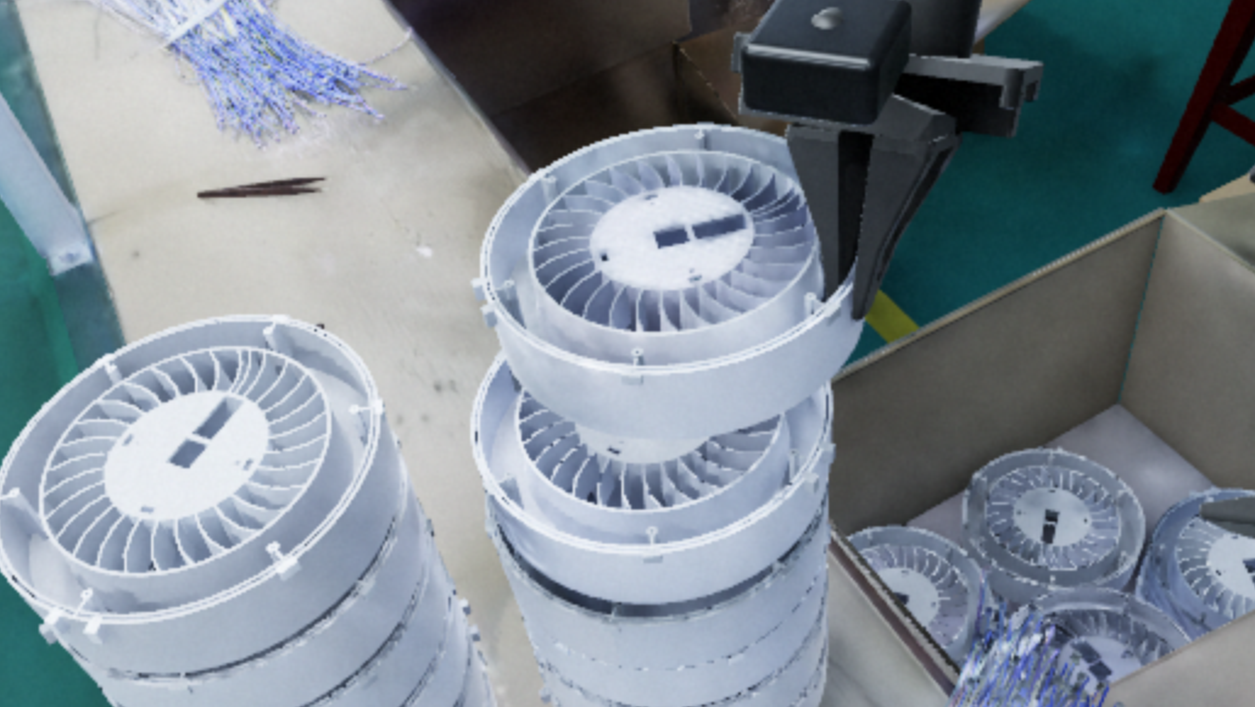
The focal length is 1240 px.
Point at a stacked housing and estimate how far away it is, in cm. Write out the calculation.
Pixel: (106, 515)
Endpoints: (12, 583), (384, 409)
Size in the image = sqrt((384 - 12)^2 + (583 - 409)^2) = 411 px
True size ≈ 15.8 cm
Depth = focal length * true size / size in the image = 1240 * 15.8 / 411 = 47.7 cm
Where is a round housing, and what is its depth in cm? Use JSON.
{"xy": [608, 337], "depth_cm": 47.6}
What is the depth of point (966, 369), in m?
1.096
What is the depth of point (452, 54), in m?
1.646
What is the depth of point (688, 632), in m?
0.527
